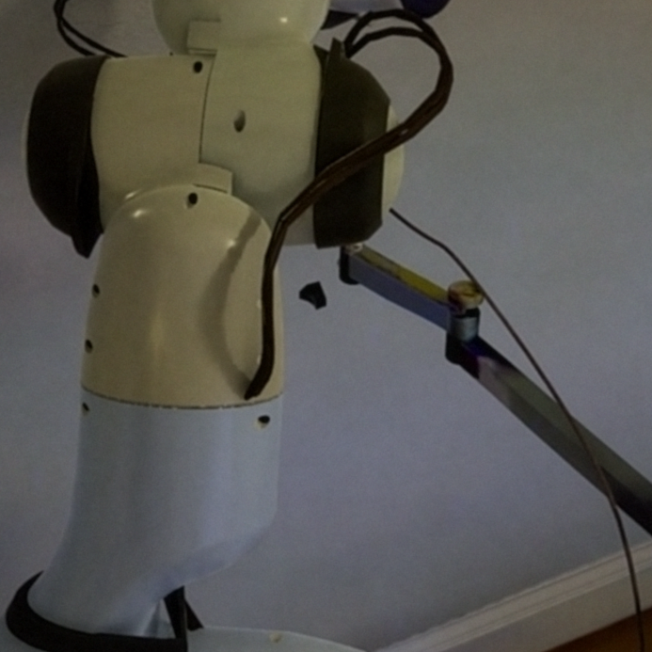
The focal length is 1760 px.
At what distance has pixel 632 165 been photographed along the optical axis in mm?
2241

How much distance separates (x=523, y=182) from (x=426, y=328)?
22.1 centimetres

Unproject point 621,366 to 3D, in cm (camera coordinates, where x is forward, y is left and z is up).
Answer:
(244.8, -41.1, -5.6)

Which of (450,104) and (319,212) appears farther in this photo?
(450,104)

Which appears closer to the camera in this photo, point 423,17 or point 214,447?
point 214,447

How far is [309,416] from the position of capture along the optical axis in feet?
7.175

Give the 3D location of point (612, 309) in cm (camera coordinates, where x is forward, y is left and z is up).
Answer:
(237.2, -38.6, 2.3)

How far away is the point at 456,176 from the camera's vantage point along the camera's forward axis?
82.55 inches

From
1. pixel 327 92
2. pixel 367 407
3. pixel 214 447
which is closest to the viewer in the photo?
pixel 214 447

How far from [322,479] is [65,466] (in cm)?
37.4

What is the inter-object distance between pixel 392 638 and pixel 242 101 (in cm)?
164.3

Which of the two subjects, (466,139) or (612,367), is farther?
(612,367)

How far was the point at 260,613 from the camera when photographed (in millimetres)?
2338

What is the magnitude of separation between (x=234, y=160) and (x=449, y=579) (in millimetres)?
1614

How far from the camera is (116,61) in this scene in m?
1.008

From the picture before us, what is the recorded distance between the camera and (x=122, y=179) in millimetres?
969

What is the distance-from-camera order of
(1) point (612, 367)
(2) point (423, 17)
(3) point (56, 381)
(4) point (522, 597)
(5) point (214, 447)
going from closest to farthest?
(5) point (214, 447)
(2) point (423, 17)
(3) point (56, 381)
(1) point (612, 367)
(4) point (522, 597)

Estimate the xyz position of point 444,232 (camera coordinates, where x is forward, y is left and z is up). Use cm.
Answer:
(213.6, -14.4, 11.3)

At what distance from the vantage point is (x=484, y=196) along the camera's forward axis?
213.7 cm

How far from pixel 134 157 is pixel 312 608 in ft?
4.906

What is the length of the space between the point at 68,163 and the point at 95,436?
0.506 ft

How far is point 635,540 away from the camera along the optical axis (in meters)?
2.690

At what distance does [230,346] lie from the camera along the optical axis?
91.6 centimetres
